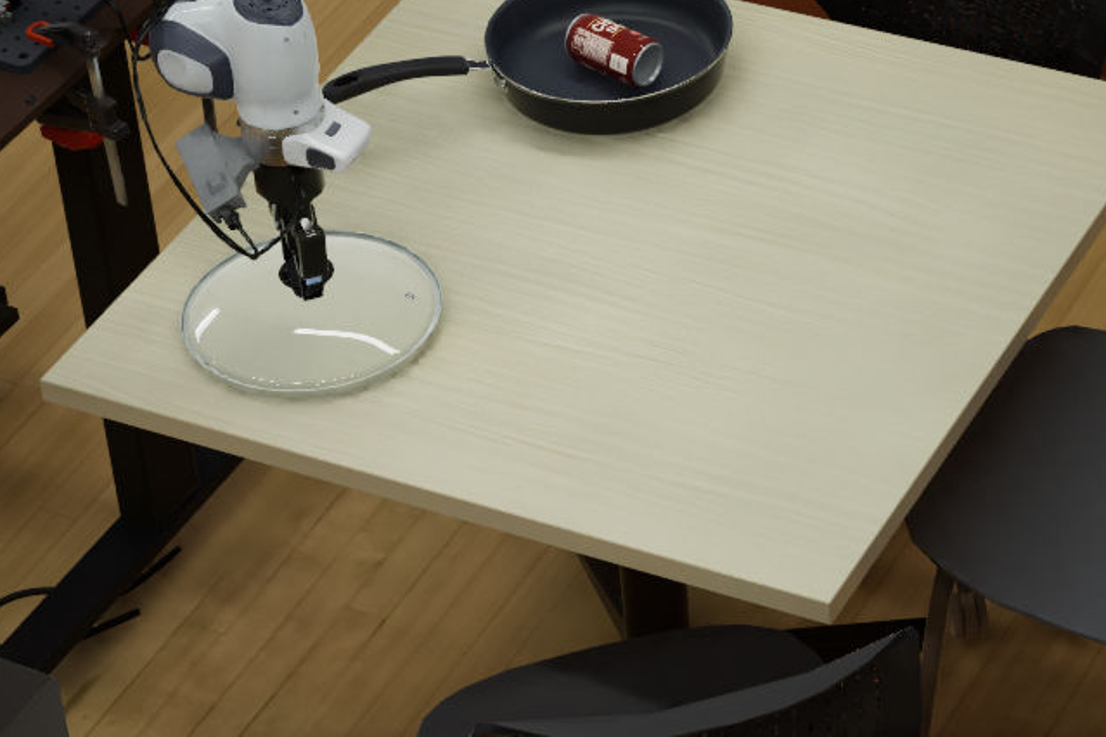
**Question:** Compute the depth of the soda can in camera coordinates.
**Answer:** Around 4.72 metres

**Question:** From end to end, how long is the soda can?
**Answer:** Around 0.11 metres

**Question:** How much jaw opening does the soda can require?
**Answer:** Around 0.06 metres

